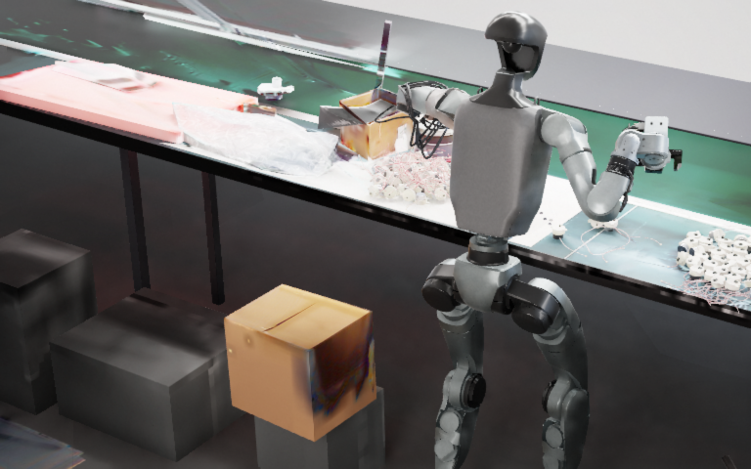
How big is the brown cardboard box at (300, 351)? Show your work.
Actual size: about 38.8 cm
Edge pixels: (297, 288), (304, 437)
Apparent size = sqrt((304 - 297)^2 + (437 - 288)^2) = 149 px
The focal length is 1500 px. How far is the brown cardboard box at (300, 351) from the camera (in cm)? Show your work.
Depth = focal length * actual size / apparent size = 1500 * 38.8 / 149 = 390.6 cm
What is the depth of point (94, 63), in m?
4.567
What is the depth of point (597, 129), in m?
4.097
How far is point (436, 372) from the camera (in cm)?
436.6
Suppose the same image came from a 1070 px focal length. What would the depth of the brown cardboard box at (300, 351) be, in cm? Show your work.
Depth = focal length * actual size / apparent size = 1070 * 38.8 / 149 = 278.6 cm
